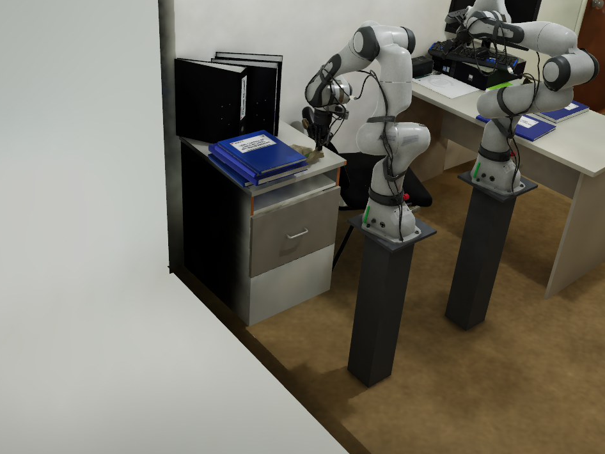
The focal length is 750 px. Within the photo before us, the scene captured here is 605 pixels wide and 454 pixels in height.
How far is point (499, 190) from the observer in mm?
2958

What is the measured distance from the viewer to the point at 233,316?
11.032 ft

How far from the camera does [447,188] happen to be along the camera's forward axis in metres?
4.47

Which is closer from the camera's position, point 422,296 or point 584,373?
point 584,373

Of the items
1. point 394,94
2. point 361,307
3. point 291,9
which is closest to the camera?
point 394,94

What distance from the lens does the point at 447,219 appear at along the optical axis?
4.17m

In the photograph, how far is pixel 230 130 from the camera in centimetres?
316.3

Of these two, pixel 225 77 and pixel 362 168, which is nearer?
pixel 225 77

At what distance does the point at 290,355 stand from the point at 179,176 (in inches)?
37.42

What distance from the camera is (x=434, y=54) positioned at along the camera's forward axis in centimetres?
394.2

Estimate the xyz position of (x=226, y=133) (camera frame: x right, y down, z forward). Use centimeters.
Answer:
(-32.4, -39.5, 317.8)

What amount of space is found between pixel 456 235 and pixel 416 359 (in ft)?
3.42

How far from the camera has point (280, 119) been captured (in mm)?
3606

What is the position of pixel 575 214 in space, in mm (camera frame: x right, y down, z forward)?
(1235, -56, 3373)

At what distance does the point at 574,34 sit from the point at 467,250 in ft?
3.36

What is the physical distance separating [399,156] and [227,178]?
31.53 inches

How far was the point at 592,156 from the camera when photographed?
3.30m
